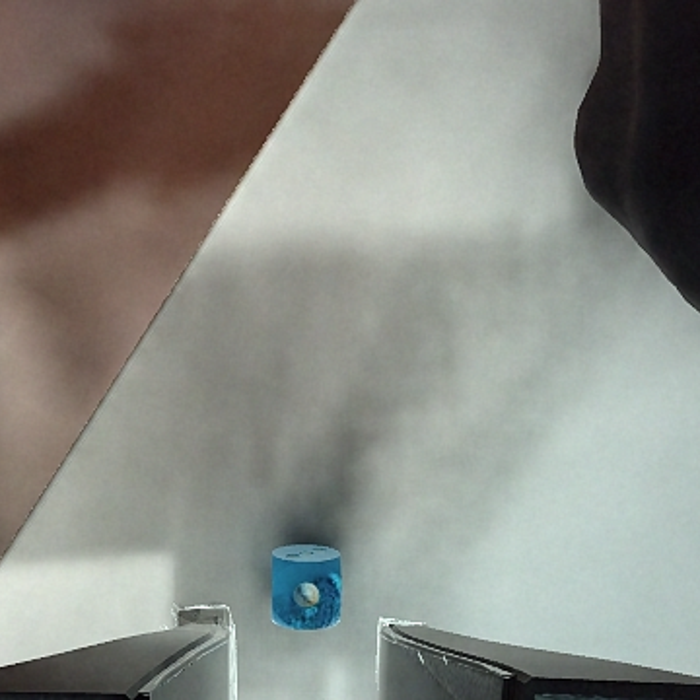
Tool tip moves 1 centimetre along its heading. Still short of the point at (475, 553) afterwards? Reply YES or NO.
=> YES
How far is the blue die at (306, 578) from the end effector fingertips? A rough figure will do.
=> 2 centimetres
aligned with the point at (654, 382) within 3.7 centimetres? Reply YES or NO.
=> NO
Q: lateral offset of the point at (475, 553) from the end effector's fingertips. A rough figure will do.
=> right: 3 centimetres
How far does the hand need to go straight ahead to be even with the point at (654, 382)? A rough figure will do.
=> 3 centimetres
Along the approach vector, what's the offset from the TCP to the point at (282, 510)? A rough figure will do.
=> 3 centimetres
